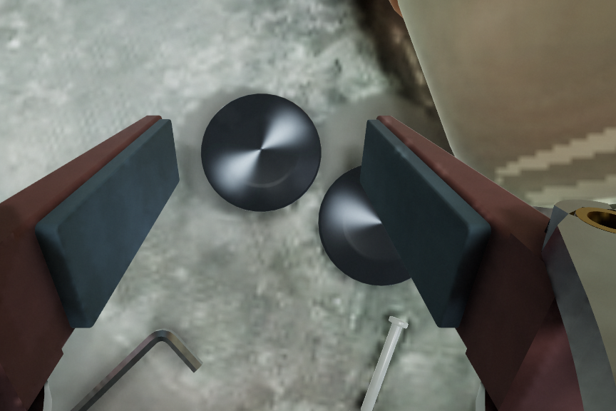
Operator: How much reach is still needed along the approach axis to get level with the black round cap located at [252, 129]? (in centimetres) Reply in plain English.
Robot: The axial distance from the jaws to the black round cap located at [252, 129] is 2.8 cm.
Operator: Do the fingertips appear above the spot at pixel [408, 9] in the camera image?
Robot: No.
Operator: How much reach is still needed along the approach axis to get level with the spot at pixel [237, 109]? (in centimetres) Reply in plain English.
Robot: The axial distance from the jaws to the spot at pixel [237, 109] is 3.3 cm.
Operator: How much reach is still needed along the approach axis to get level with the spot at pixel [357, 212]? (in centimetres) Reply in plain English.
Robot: The axial distance from the jaws to the spot at pixel [357, 212] is 1.0 cm.
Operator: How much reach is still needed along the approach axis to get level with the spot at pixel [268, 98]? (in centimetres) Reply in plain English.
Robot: The axial distance from the jaws to the spot at pixel [268, 98] is 3.6 cm.
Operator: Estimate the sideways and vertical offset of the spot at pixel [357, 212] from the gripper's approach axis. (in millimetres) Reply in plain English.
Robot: The alignment correction needed for the spot at pixel [357, 212] in the tool frame is 32 mm to the right and 29 mm down.
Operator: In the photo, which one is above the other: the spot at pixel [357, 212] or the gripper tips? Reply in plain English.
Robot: In the photo, the gripper tips are above the spot at pixel [357, 212].
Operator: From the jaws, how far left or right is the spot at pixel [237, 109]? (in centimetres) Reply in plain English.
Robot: For the fingers to line up with the spot at pixel [237, 109], the hand should shift 1.3 cm to the left.
